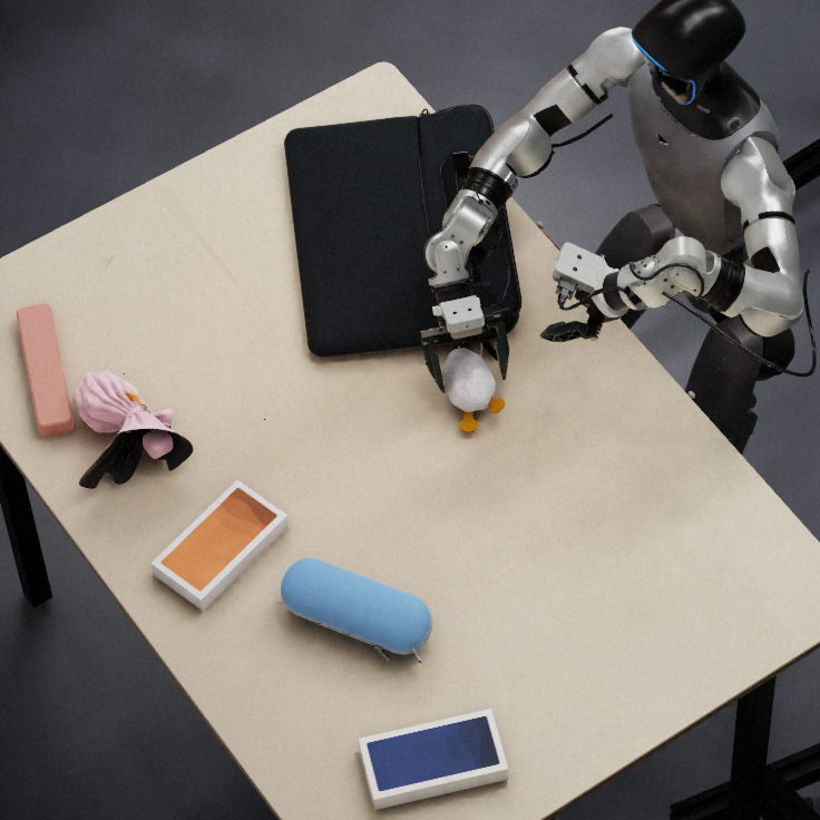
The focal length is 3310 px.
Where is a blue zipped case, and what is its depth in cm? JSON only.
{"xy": [349, 615], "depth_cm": 420.1}
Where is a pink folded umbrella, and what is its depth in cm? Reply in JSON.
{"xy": [115, 399], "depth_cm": 436.5}
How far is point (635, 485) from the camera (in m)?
4.385
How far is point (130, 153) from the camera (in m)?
5.672
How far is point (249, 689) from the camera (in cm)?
420.6
